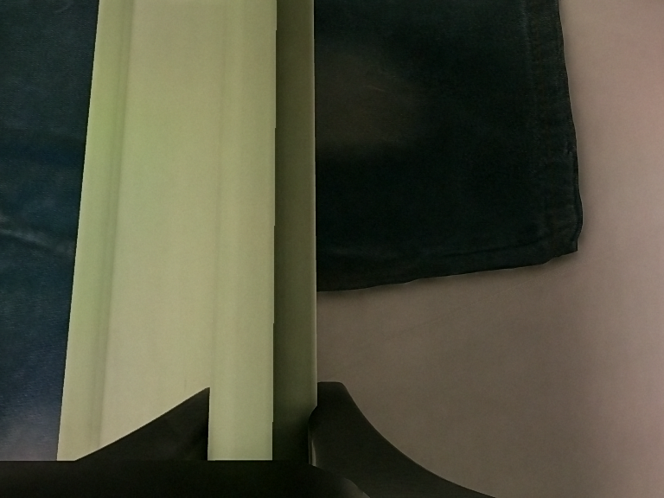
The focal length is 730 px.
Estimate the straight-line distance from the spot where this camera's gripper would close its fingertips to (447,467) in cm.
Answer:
27.3

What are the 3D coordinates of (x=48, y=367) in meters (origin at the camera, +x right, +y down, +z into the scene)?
(-0.140, 0.059, 0.362)

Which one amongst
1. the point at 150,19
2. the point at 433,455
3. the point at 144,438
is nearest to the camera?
the point at 144,438

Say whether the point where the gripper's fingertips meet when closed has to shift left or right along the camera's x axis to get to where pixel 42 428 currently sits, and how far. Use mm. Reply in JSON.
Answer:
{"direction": "left", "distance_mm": 132}

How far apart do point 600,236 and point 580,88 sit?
0.309 feet

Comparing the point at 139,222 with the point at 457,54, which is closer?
the point at 139,222

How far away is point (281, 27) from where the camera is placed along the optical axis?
0.110 m

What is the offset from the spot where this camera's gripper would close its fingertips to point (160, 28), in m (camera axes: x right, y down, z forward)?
(-0.055, -0.109, 0.149)

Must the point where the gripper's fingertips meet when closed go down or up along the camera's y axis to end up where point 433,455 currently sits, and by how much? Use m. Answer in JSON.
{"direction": "down", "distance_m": 0.077}

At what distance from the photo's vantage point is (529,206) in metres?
0.411

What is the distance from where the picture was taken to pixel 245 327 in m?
0.086

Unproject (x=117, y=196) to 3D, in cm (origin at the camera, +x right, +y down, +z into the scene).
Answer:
(-10.0, -2.4, 33.9)

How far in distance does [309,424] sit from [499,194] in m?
0.336

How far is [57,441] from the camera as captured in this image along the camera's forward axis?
1.156ft

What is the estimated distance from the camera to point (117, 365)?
0.917 feet

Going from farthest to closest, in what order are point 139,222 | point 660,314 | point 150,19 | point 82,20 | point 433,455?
point 82,20
point 660,314
point 433,455
point 150,19
point 139,222

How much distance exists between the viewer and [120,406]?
0.852 feet

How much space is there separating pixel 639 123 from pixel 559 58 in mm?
61

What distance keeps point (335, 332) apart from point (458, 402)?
0.243 ft

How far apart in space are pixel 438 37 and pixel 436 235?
12.6cm

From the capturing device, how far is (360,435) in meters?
0.087

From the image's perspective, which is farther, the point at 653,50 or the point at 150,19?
the point at 653,50

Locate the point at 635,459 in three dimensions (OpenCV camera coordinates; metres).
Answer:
(0.157, 0.109, 0.378)

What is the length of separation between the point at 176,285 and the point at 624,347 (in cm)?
28.9

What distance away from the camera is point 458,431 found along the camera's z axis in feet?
1.233

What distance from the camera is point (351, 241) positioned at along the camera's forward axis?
1.306 ft

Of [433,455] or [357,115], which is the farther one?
[357,115]
